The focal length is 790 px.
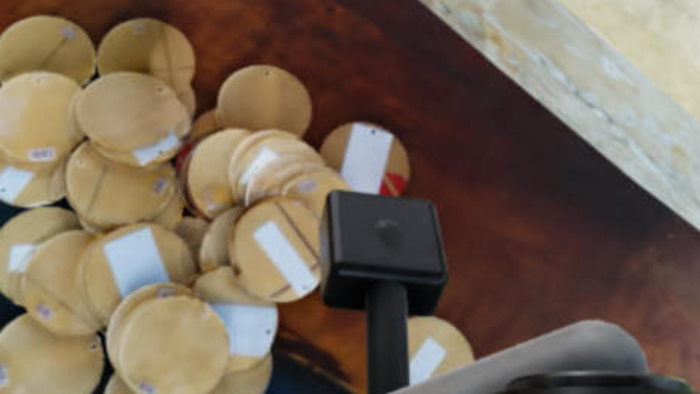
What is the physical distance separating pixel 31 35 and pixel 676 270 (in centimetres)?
37.8

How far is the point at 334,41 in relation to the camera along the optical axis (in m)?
0.46

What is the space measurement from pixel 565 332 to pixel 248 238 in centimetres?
22.4

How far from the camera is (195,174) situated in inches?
15.65

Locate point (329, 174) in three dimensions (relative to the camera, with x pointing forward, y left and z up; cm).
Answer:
(41.5, 1.1, 1.2)

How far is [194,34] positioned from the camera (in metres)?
0.44

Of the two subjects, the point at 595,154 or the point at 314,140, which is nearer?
the point at 314,140

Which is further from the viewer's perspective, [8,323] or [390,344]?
[8,323]

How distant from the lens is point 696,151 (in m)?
0.83

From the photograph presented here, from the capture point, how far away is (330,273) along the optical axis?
0.27m

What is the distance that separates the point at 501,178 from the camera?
0.45 metres

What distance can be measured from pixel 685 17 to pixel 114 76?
1366mm

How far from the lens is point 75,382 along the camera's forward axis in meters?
0.36

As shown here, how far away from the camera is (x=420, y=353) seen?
1.315 feet

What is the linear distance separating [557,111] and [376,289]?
0.60 meters

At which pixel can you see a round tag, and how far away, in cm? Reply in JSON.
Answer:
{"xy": [12, 263], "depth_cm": 37.7}

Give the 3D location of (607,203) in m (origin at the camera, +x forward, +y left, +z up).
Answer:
(0.457, -0.150, -0.004)
